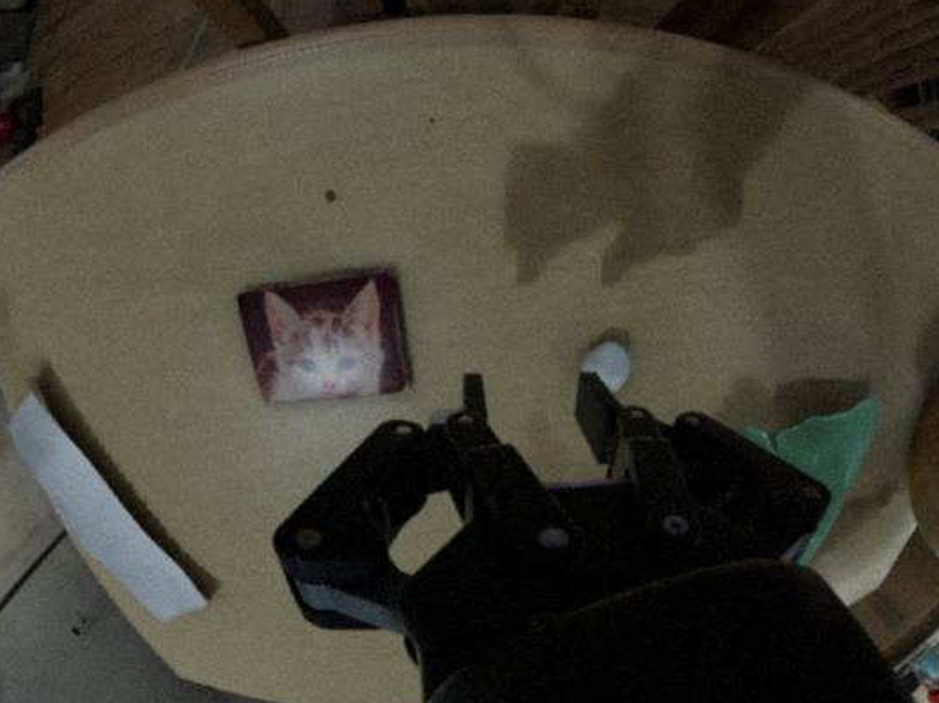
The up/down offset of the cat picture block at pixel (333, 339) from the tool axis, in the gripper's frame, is 0.1 in up.
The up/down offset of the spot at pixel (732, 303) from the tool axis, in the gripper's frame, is 0.9 in up.
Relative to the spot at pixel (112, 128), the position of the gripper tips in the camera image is lower.
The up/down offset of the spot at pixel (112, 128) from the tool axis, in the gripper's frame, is 6.2 in up.
